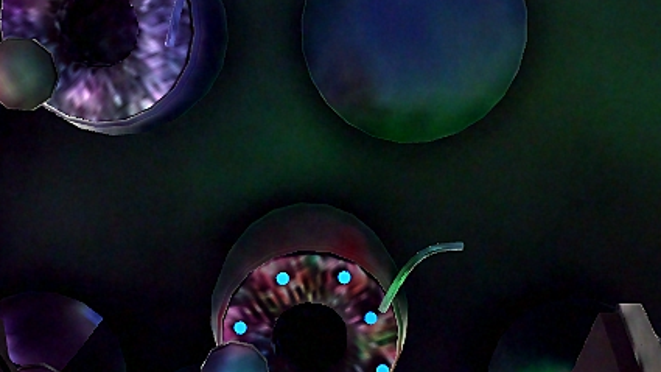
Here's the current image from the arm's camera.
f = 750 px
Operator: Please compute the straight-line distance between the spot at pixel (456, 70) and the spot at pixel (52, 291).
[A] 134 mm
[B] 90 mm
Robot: [A] 134 mm
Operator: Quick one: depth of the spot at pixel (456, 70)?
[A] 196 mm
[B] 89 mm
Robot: [A] 196 mm
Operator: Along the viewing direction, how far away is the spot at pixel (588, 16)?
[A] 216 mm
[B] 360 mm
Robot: [A] 216 mm
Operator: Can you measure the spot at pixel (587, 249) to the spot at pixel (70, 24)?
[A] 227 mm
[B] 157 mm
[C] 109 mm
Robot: [B] 157 mm
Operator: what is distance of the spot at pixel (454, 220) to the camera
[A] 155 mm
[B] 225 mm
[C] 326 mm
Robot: [B] 225 mm
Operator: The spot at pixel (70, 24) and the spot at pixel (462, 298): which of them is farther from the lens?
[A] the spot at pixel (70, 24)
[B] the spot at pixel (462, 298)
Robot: [B] the spot at pixel (462, 298)
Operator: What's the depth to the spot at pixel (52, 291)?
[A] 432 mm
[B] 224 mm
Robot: [B] 224 mm
